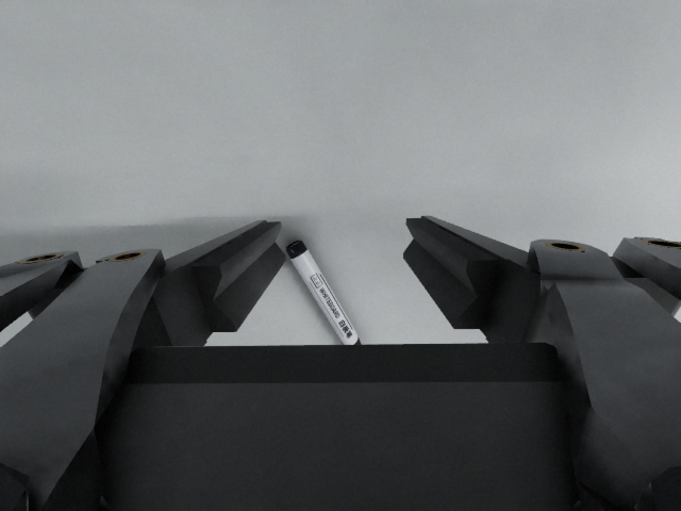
Prompt: What's the camera's distance to the point at (658, 203), in meters?
Response: approximately 0.227 m

Prompt: does the point at (475, 56) exceed 0.3 m in distance from the camera
(Y/N)
Response: N

Prompt: Distance of the point at (39, 5) relative to the point at (289, 144), in meters?
Response: approximately 0.136 m

Prompt: Give the 3D distance separating the point at (213, 197) and the point at (475, 56). In meters, please.
Response: approximately 0.216 m

